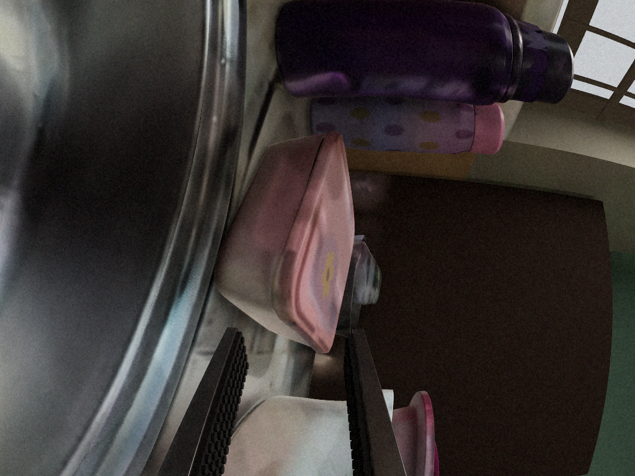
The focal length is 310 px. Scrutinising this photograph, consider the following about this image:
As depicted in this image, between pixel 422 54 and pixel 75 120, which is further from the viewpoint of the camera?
pixel 422 54

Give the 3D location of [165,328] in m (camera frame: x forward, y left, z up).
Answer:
(0.133, 0.073, -0.043)

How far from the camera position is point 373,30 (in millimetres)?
198

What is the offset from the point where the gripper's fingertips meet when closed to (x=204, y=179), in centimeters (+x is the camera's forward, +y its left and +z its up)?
(3.4, 5.2, 7.9)

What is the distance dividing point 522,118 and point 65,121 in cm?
55.8

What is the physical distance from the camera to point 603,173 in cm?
36.2

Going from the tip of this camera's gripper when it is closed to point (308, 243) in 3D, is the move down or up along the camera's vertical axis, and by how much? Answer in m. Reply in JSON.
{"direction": "up", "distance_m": 0.044}

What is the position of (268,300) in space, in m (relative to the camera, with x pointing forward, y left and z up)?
(0.161, 0.026, -0.033)

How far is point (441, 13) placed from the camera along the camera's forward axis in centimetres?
18.1

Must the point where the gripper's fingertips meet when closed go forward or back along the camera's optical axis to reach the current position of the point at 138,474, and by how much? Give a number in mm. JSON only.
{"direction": "back", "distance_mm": 22}

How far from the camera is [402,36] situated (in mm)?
195

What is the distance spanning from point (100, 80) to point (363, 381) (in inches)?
9.06

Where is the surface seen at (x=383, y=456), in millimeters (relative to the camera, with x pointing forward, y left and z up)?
(66, -17, -57)

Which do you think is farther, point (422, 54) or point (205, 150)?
point (422, 54)

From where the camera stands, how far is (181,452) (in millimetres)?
64

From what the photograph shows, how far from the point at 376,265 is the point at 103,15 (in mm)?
385

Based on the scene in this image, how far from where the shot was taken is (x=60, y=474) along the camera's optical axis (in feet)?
0.213

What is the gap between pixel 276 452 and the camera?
185mm

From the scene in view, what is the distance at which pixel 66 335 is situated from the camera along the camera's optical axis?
4.53 inches

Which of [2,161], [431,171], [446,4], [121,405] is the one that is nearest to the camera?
[121,405]

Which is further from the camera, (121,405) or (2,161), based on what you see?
(2,161)

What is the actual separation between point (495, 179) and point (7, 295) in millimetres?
645

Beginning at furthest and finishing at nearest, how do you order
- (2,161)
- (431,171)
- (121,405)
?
(431,171) → (2,161) → (121,405)

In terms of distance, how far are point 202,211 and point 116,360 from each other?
0.087 m

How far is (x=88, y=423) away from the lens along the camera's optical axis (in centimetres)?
8.6

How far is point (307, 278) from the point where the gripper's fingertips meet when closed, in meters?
0.060

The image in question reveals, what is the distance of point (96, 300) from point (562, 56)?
0.365m
